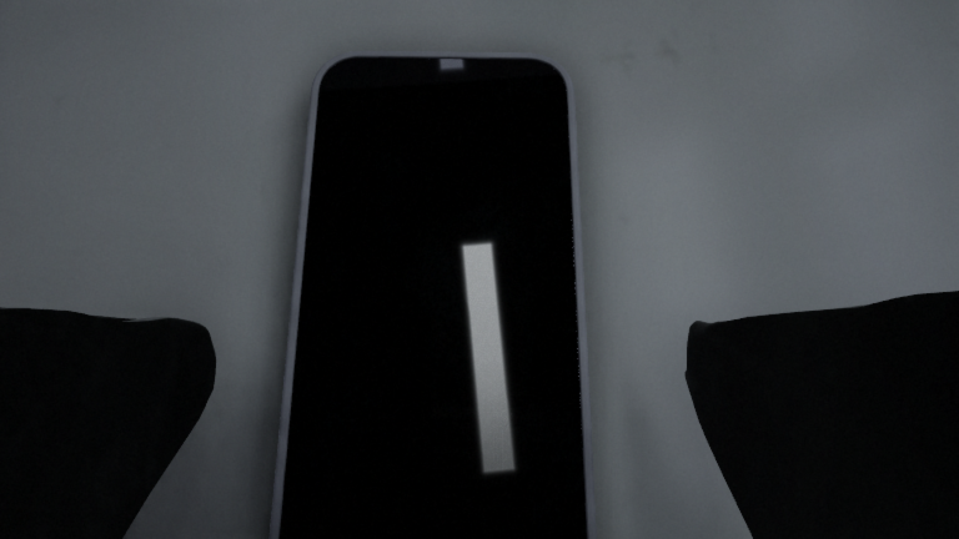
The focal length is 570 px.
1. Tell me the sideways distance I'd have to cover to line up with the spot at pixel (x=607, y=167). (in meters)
right by 0.044 meters
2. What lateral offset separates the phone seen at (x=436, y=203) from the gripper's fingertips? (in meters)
left by 0.005 meters
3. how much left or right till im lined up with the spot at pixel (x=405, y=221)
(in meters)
left by 0.013 meters
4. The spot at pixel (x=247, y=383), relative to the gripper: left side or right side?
left
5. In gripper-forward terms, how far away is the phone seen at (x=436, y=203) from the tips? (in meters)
0.055 meters
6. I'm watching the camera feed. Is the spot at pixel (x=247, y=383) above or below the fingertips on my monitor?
below
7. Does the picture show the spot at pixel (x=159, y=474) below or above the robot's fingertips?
below
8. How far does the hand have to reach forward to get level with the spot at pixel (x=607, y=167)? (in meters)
0.075 meters
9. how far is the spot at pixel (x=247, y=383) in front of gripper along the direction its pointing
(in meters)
0.026 meters
